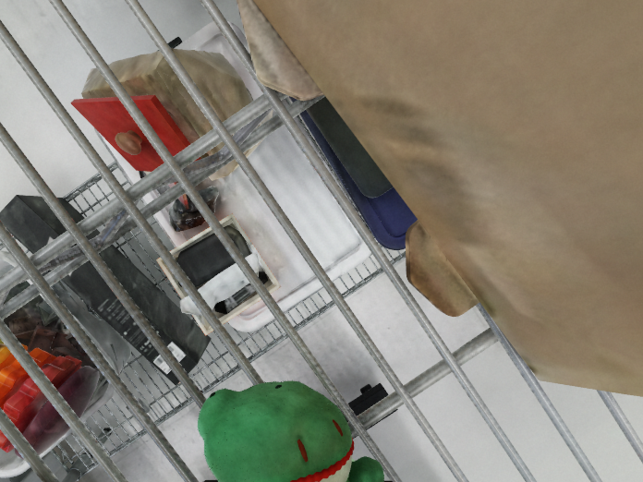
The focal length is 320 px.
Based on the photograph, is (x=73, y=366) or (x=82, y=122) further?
(x=82, y=122)

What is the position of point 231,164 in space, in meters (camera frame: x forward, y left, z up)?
(0.449, 0.140, 0.112)

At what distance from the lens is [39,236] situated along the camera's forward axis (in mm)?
487

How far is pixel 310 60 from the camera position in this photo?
0.093 m

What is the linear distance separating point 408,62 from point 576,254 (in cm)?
5.8

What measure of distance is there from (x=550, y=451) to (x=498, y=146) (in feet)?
4.105

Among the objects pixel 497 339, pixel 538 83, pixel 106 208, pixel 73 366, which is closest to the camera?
pixel 538 83

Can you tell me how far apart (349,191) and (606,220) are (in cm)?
44.6

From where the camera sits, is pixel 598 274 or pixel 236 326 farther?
pixel 236 326

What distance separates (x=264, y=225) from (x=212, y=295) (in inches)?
5.62

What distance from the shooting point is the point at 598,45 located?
0.193 ft

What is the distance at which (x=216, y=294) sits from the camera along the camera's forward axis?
1.449ft

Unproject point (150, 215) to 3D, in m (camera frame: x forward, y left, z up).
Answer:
(0.119, 0.072, 0.010)

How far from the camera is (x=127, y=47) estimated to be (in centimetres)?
73.0

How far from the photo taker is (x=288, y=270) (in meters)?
0.519

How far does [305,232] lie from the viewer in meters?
0.522

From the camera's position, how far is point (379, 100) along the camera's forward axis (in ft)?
0.288
